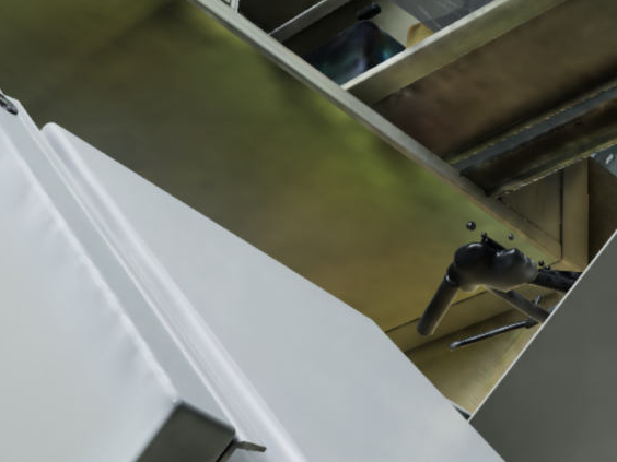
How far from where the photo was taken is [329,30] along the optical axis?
5.502 ft

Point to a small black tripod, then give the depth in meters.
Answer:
[484, 257], 1.186 meters

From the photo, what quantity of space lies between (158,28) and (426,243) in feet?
1.114

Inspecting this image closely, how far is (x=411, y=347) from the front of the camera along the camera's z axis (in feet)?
5.099

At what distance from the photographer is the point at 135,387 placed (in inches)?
22.47

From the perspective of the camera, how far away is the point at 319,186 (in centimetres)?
134.5

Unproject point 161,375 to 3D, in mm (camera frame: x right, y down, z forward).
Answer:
(-52, 51, 564)

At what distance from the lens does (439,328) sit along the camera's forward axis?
4.982 feet

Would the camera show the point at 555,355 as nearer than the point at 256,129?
Yes

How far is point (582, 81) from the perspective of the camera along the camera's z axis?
1250 mm

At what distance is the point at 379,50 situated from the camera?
4.504 feet

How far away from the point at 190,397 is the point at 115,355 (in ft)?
0.148

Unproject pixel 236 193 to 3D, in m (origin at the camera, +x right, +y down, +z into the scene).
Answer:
(-0.061, -0.032, 1.365)

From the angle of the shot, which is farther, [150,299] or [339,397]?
[339,397]

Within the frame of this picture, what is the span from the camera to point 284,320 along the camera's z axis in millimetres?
826

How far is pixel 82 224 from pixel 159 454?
17.2 centimetres

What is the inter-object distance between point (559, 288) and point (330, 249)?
27.5 cm

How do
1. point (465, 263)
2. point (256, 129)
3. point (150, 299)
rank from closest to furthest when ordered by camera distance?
1. point (150, 299)
2. point (465, 263)
3. point (256, 129)
